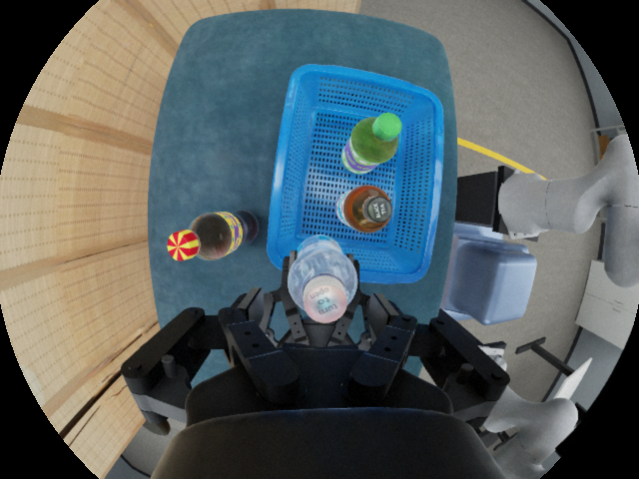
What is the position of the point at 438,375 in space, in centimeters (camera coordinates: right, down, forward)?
(5.6, 6.4, 8.2)

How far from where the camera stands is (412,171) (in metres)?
0.380

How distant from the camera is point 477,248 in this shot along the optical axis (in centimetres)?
54.3

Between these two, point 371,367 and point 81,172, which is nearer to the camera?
point 371,367

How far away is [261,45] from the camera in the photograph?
37.2 cm

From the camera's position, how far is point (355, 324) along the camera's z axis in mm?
468

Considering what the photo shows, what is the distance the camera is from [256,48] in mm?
373

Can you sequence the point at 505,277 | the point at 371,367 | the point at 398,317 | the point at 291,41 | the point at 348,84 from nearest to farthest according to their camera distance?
the point at 371,367, the point at 398,317, the point at 348,84, the point at 291,41, the point at 505,277

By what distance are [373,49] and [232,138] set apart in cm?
38.7

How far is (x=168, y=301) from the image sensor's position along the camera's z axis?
45.2cm

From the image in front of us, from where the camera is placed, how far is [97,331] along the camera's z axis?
1.964ft

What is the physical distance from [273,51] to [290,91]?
21.7 cm

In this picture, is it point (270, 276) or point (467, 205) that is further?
point (467, 205)

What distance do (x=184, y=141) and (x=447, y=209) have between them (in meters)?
0.603

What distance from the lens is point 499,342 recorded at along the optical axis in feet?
1.624

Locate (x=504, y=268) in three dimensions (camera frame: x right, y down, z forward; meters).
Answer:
(0.473, 0.075, 0.433)
